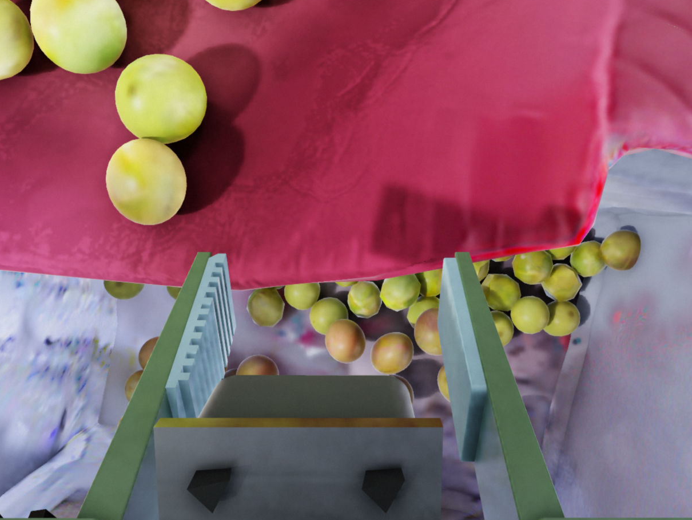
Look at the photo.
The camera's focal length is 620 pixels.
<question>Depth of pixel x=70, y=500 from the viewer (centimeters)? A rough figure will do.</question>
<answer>46</answer>
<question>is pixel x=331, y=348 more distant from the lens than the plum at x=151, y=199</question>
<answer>yes</answer>
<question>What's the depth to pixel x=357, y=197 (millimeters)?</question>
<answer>214</answer>
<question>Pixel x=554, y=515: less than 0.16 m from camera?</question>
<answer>yes</answer>
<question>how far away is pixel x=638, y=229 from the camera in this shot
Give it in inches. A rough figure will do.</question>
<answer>20</answer>
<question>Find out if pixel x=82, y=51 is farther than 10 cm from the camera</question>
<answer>yes</answer>
